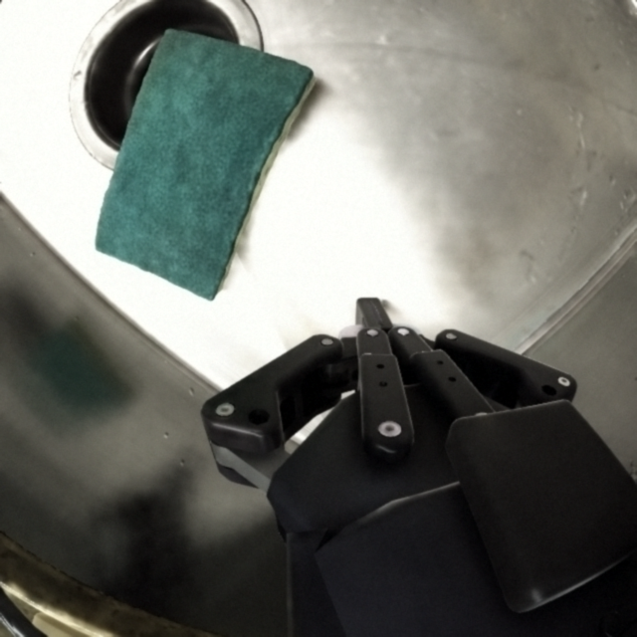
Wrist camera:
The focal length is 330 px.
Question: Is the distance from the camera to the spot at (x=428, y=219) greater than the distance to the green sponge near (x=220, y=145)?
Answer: Yes.

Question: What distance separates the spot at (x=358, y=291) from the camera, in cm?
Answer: 16.9 cm.

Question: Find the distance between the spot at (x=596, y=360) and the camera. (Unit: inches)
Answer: 5.2 in.

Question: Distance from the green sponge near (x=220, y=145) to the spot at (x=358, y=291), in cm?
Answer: 9.7 cm.

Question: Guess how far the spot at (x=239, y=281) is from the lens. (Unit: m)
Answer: 0.168 m.

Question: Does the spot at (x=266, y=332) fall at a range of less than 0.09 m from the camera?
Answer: No.

